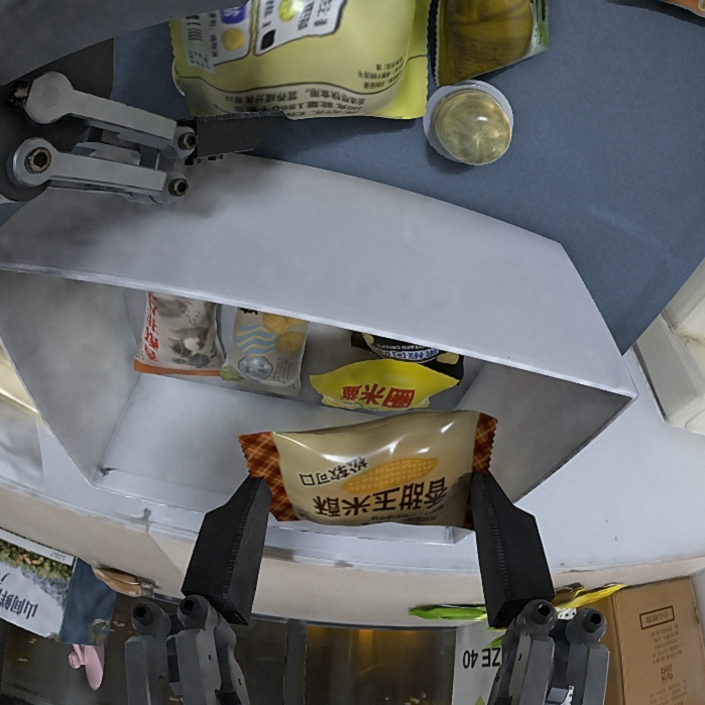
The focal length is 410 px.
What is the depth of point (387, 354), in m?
0.254
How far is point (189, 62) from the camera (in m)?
0.103
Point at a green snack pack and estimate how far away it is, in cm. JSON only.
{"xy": [431, 611], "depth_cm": 53.2}
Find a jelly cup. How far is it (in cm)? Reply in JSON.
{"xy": [484, 131], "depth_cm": 15.1}
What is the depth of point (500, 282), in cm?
17.2
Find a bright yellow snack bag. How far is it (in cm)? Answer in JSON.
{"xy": [405, 377], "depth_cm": 26.8}
